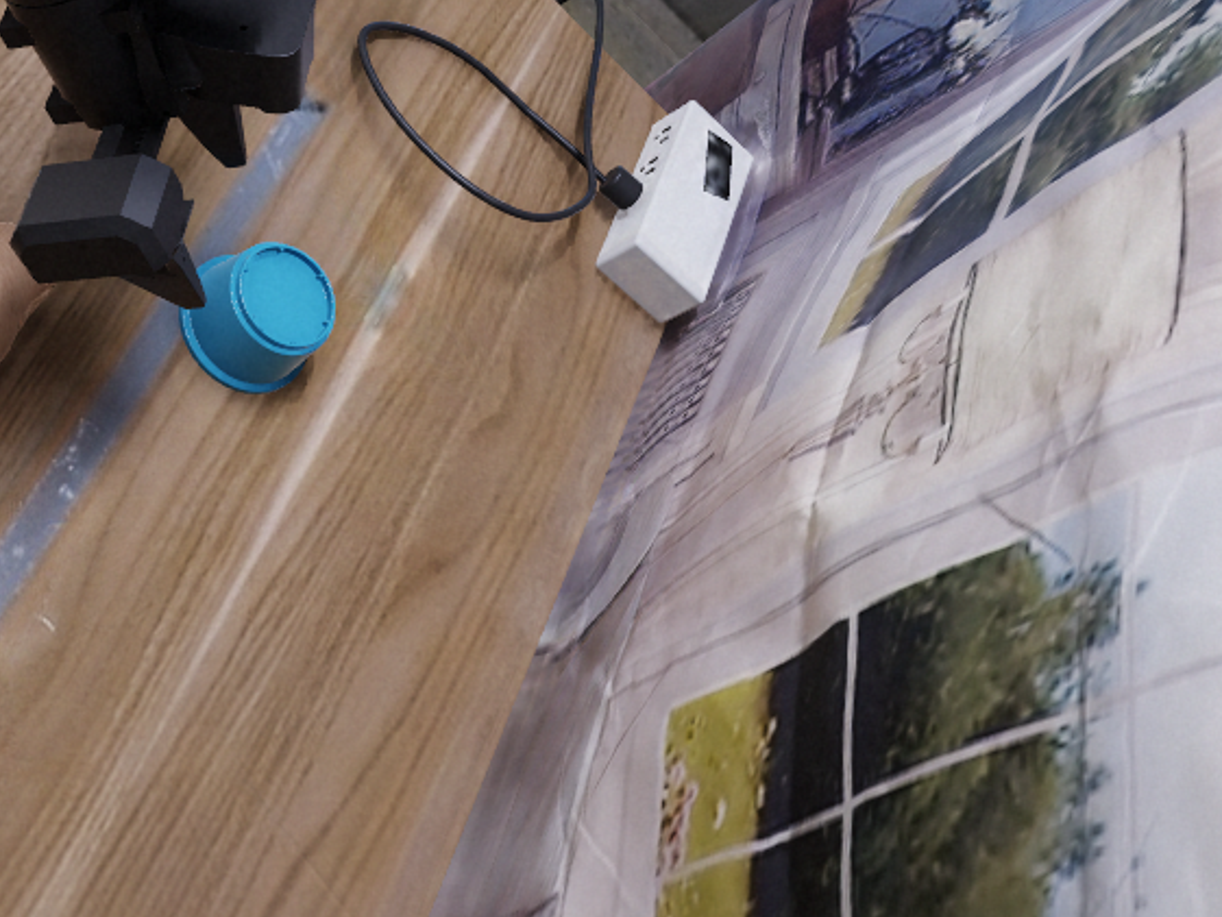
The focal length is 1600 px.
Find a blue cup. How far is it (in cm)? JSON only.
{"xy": [275, 323], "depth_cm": 79.2}
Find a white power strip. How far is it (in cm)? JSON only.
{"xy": [709, 166], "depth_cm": 104.7}
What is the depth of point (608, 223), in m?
1.032
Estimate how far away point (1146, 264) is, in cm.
57.3
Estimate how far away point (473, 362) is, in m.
0.920
